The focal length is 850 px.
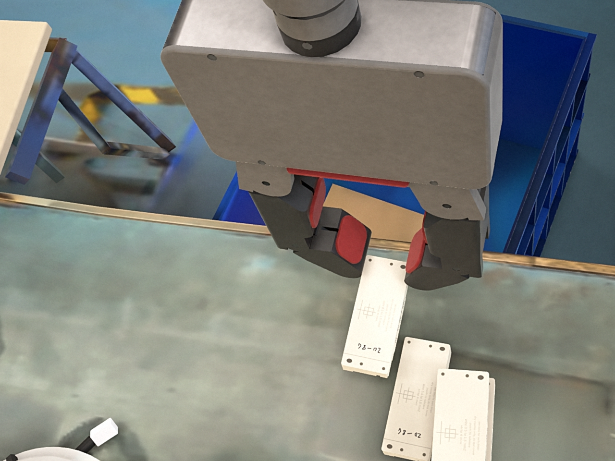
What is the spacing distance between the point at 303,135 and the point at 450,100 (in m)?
0.10

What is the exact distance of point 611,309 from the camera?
0.68m

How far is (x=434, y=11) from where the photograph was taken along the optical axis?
42.1cm

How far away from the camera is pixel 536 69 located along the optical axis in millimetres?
1357

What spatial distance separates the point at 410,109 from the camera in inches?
17.27

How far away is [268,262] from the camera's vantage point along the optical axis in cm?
75.7

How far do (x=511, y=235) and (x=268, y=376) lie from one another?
539 millimetres

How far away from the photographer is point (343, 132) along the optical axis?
47.6 centimetres

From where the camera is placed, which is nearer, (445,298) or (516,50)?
(445,298)

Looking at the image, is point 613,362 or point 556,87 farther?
point 556,87

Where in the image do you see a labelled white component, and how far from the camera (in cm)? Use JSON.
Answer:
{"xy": [366, 345], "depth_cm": 65.1}

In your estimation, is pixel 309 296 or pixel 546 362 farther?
pixel 309 296

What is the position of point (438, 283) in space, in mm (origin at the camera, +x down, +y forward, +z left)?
(40, 647, -100)

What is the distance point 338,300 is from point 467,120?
1.053ft

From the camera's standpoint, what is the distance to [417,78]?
413 millimetres

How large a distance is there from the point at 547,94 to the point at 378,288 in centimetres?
85.9

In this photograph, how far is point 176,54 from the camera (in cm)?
44.7

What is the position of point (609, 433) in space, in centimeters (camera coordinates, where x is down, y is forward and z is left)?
(15.3, 63.9, -22.8)
